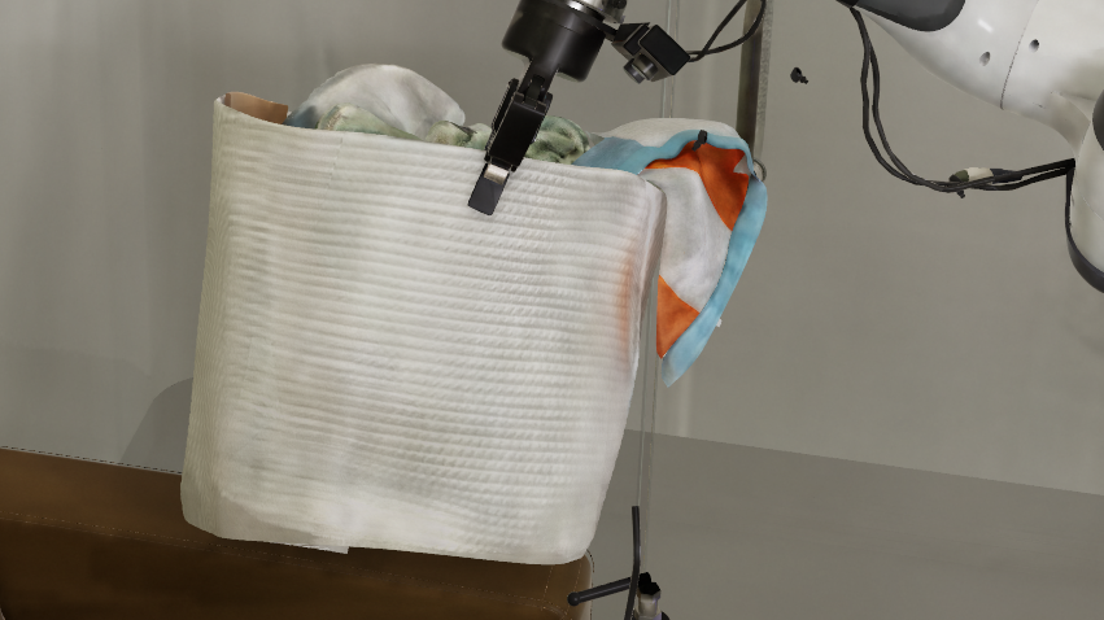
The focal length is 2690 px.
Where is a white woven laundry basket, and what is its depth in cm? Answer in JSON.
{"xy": [340, 295], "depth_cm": 215.6}
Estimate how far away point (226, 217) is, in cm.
222.9
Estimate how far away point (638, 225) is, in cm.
226.4
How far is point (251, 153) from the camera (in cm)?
220.8
